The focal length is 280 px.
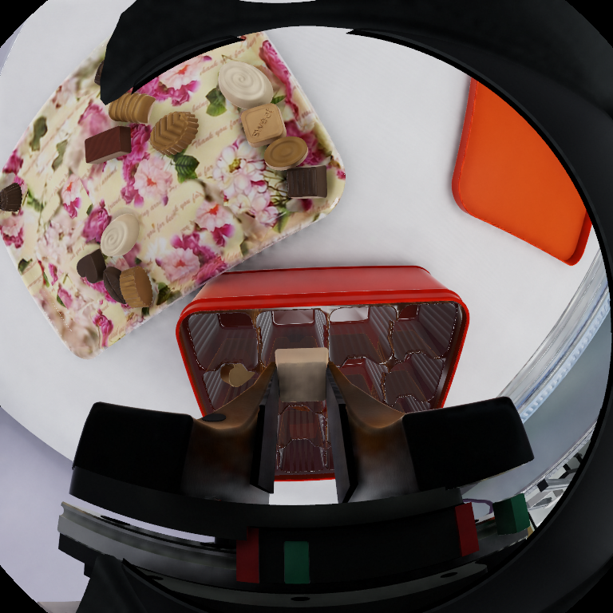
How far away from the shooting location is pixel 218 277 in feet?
0.62

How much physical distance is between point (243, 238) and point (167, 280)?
0.07 metres

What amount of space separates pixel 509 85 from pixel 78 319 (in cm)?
30.5

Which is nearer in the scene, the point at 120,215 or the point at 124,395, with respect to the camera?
the point at 120,215

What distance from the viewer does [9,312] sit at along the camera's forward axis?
0.660 feet

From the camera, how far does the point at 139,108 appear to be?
4.91 inches

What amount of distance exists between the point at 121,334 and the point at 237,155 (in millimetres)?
170

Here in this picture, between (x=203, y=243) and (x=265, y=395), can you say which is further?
(x=203, y=243)

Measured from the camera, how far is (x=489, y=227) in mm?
187

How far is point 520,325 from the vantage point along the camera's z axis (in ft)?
0.75

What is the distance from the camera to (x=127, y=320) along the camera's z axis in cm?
20.0

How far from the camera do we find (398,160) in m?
0.17

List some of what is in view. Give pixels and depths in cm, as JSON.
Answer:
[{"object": "brown ridged chocolate", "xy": [171, 142], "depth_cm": 13.8}, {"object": "dark ribbed chocolate", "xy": [314, 179], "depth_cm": 14.9}, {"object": "red chocolate box", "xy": [264, 285], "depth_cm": 17.0}, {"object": "small oval caramel chocolate", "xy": [275, 153], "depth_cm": 14.6}, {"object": "dark rectangular chocolate", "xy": [108, 145], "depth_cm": 13.3}, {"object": "white swirl chocolate", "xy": [112, 237], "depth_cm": 16.2}]

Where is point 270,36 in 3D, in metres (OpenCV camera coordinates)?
(-0.024, -0.185, 0.123)

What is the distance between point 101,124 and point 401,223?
9.56 inches

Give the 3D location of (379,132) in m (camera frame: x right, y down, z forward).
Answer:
(0.050, -0.118, 0.158)

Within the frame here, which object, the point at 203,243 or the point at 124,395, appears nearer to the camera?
the point at 203,243

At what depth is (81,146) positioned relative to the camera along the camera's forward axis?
0.14 meters
